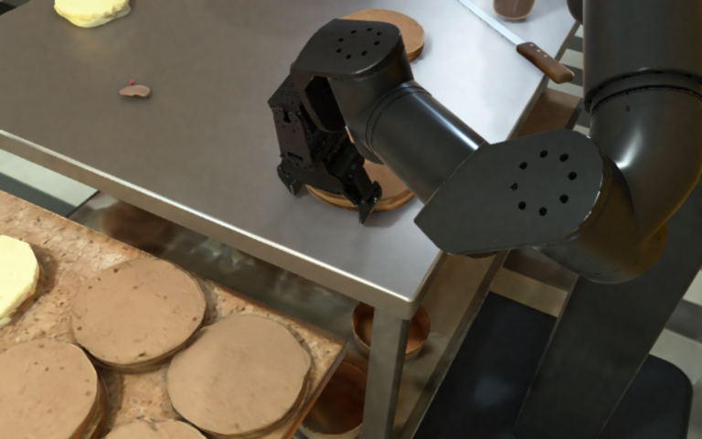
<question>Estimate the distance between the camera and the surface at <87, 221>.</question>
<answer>approx. 1.522 m</answer>
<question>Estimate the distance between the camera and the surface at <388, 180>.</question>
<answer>approx. 0.876 m</answer>
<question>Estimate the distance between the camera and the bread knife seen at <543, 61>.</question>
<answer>approx. 1.138 m</answer>
